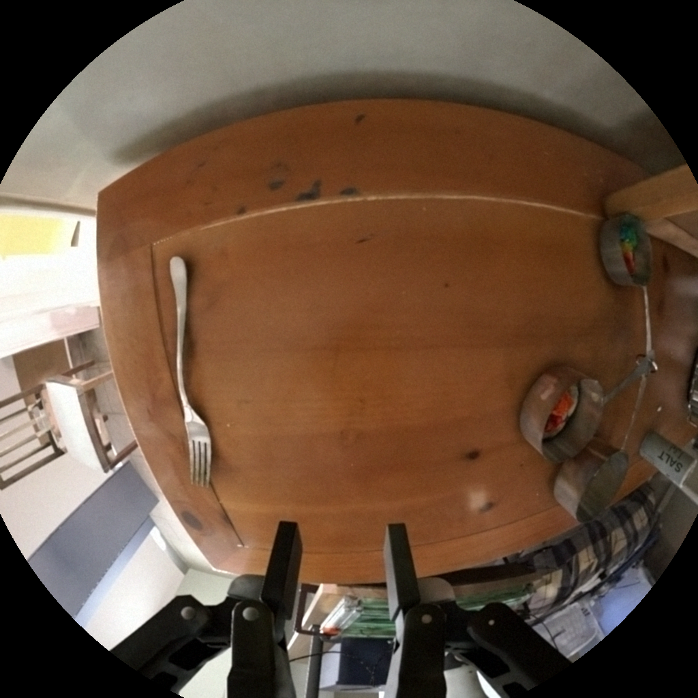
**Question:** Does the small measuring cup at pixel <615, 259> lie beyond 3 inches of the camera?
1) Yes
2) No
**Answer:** 1

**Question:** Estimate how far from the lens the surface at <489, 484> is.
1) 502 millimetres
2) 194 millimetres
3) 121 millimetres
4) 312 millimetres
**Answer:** 2

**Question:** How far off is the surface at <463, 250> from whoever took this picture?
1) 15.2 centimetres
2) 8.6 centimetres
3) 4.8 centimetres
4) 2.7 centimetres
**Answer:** 1

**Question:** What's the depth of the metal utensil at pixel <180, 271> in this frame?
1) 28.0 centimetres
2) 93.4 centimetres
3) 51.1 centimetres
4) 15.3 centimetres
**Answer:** 4

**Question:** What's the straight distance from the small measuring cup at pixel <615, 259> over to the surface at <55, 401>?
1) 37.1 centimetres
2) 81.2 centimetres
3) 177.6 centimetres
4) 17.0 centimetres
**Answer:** 3

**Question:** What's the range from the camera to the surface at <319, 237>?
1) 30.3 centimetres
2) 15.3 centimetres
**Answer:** 2

